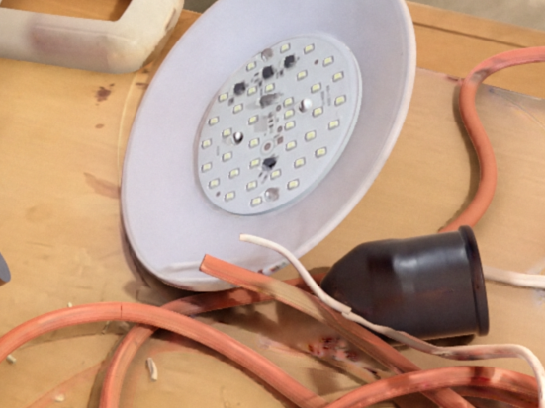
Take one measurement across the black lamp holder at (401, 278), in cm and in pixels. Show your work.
Real span ≈ 5.4 cm
Edge pixels: (339, 303), (484, 279)
Apparent span = √((484 − 339)² + (303 − 279)²) = 147 px
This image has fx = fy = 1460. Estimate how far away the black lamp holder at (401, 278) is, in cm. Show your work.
Depth = focal length × real span ÷ apparent span = 1460 × 5.4 ÷ 147 = 53.6 cm
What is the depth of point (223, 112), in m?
0.621
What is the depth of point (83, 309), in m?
0.553
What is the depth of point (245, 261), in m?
0.559
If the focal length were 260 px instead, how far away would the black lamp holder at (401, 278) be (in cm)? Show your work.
Depth = focal length × real span ÷ apparent span = 260 × 5.4 ÷ 147 = 9.6 cm
